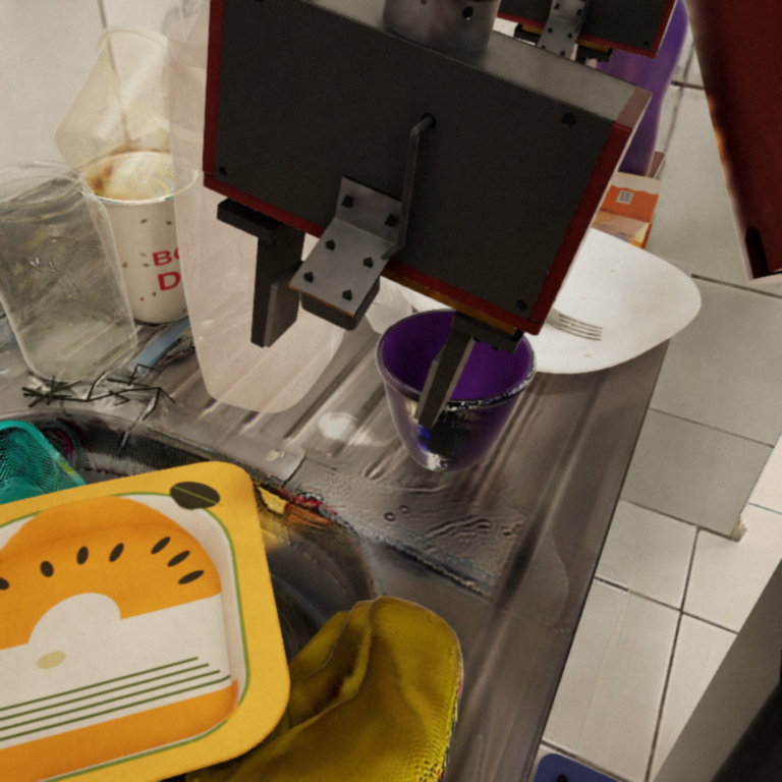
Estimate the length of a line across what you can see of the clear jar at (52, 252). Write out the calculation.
True span: about 15.2 cm
Edges: (31, 160), (83, 380)
Apparent span = sqrt((83 - 31)^2 + (380 - 160)^2) = 226 px
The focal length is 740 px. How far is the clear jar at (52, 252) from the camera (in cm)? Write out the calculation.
Distance from the camera = focal length * true span / apparent span = 740 * 15.2 / 226 = 49.8 cm
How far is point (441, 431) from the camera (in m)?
0.432
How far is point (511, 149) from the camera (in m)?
0.242
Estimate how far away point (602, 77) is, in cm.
25.2
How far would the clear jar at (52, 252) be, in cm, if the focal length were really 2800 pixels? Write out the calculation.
Distance from the camera = focal length * true span / apparent span = 2800 * 15.2 / 226 = 188.3 cm
